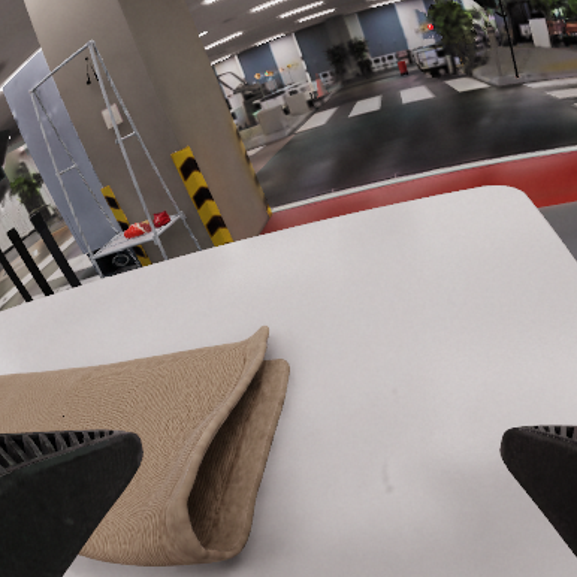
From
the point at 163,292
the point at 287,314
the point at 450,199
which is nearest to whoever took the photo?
the point at 287,314

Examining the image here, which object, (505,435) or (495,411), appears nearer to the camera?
(505,435)

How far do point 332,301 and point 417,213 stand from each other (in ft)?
0.463

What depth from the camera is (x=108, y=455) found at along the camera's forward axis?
0.258 ft

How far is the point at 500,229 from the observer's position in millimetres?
284

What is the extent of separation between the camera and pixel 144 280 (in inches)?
18.75

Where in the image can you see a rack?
(154, 236)

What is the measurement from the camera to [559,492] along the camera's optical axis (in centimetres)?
6.1

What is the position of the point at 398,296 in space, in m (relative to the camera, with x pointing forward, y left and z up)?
(0.265, -0.076, -0.006)

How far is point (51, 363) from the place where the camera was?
382mm

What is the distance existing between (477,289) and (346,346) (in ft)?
0.314

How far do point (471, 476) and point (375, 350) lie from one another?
10.2cm

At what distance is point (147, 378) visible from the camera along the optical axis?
10.69 inches

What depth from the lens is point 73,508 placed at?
6.4cm

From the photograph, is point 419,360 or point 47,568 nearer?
point 47,568

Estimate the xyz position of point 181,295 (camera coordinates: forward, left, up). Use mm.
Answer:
(396, 111, -7)

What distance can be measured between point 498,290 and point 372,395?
4.33 inches

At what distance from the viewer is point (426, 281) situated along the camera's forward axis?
266 mm
